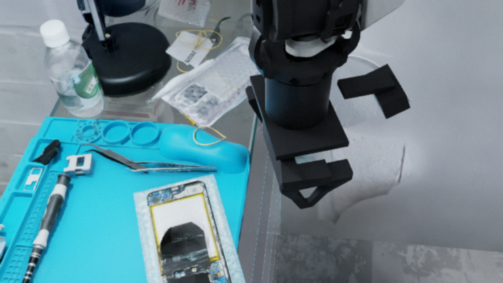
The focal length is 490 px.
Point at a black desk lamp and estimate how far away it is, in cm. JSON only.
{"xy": [118, 61], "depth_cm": 76.4}
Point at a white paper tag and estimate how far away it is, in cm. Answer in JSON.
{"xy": [176, 48], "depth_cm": 80.1}
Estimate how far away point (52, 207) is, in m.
0.607
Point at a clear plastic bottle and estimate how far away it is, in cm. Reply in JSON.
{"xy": [62, 65], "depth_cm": 66.4}
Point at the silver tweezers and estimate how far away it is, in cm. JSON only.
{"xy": [110, 154], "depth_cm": 66.5}
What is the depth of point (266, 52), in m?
0.394
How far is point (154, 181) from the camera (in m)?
0.651
